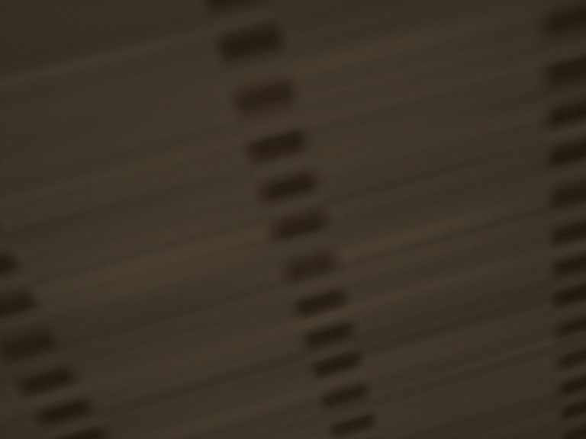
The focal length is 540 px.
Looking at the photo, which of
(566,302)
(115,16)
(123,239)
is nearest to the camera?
(115,16)

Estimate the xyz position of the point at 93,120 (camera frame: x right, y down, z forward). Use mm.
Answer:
(-54, -27, 147)

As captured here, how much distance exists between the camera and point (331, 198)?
0.551ft

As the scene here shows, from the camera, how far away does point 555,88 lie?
0.542 ft

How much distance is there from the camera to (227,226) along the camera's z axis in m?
0.17

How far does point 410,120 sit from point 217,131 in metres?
0.06

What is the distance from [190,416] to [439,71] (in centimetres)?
14.0

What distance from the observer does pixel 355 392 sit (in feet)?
0.65

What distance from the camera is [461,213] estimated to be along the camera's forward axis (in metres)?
0.18

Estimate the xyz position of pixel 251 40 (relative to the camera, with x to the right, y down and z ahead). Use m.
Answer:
(-0.011, -0.048, 0.147)

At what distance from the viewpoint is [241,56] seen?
0.15 meters

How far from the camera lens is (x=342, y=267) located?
0.18m

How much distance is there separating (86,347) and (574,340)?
0.18 m

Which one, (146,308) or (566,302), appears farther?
(566,302)

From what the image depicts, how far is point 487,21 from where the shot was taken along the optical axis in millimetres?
154

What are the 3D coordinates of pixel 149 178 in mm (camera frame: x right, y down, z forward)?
(-41, -12, 156)

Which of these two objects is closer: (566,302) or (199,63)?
(199,63)

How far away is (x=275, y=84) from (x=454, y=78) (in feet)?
0.17

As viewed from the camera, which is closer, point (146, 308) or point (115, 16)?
point (115, 16)

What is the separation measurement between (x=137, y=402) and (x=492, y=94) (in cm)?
15.1

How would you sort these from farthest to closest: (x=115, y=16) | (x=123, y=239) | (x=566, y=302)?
1. (x=566, y=302)
2. (x=123, y=239)
3. (x=115, y=16)

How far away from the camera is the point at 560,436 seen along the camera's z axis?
0.23 meters

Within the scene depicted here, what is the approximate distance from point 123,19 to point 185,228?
60mm
